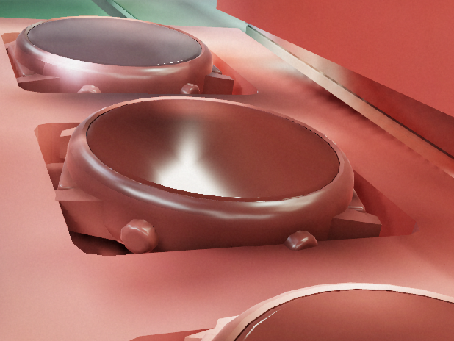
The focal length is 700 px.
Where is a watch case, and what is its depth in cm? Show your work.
Location: (189, 160)
Edge pixels: (60, 176), (353, 171)
Size in pixels = √((353 - 60)² + (176 - 171)²) = 293 px
Physical size ≈ 4.9 cm
Distance from the camera = focal length · physical size / size in pixels = 700 · 4.9 / 293 = 11.7 cm
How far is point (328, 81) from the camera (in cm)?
19.4
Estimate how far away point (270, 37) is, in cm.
22.4
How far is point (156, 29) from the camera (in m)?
0.192
